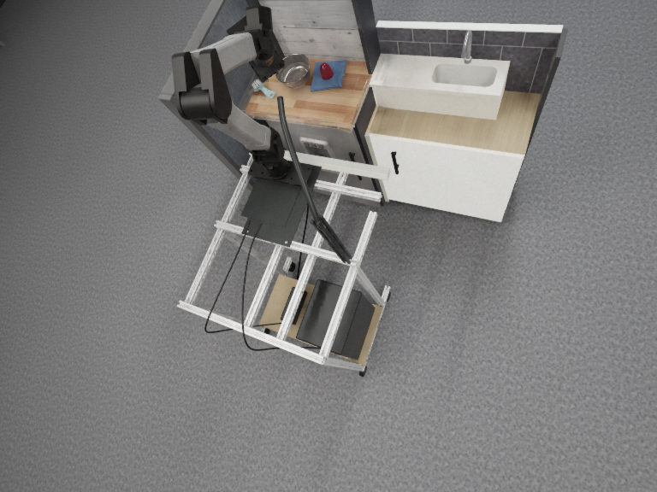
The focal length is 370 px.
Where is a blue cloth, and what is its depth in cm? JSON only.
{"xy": [326, 85], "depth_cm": 116.8}
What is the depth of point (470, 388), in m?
1.316
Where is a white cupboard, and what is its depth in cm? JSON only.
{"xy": [431, 179], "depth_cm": 133.1}
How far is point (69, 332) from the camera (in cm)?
189.4
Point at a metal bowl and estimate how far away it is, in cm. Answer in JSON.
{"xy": [297, 77], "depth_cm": 122.3}
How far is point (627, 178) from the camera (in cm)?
140.6
